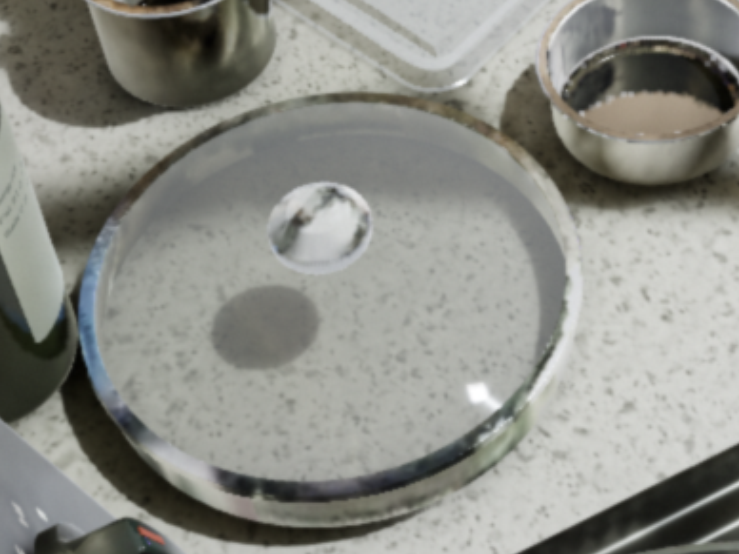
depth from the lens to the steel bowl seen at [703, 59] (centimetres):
94.6
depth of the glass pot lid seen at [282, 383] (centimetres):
81.0
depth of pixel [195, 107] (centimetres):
96.6
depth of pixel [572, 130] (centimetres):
89.4
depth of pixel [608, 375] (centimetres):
84.1
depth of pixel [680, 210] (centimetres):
89.3
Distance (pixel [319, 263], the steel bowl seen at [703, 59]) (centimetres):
25.2
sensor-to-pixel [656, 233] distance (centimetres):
88.6
